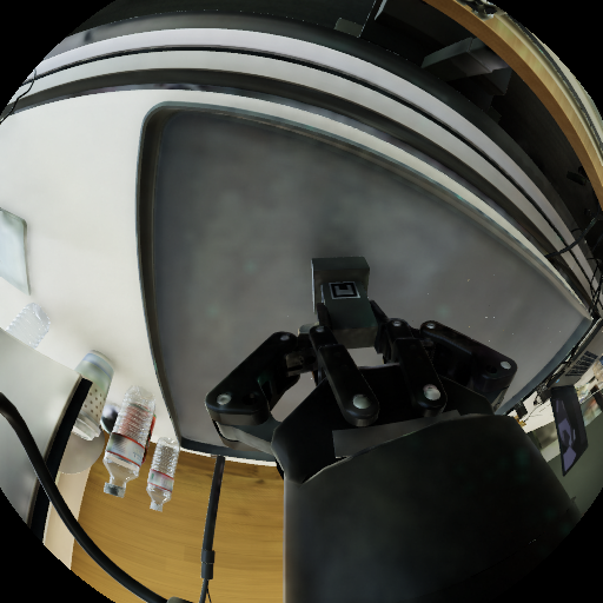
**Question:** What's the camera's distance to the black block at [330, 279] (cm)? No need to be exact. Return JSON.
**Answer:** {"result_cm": 18}

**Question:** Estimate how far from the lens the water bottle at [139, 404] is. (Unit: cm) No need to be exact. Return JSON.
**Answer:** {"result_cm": 31}

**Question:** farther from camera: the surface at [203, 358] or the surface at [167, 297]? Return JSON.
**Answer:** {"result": "surface at [203, 358]"}

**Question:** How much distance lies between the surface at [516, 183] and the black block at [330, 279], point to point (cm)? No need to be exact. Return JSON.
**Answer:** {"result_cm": 42}

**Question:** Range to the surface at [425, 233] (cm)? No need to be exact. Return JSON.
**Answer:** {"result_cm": 19}

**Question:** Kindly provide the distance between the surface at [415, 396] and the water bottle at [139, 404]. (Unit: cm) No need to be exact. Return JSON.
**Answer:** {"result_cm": 40}

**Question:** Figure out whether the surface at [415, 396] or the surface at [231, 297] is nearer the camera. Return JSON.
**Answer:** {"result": "surface at [415, 396]"}

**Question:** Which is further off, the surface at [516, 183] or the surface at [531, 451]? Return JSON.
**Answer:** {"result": "surface at [516, 183]"}

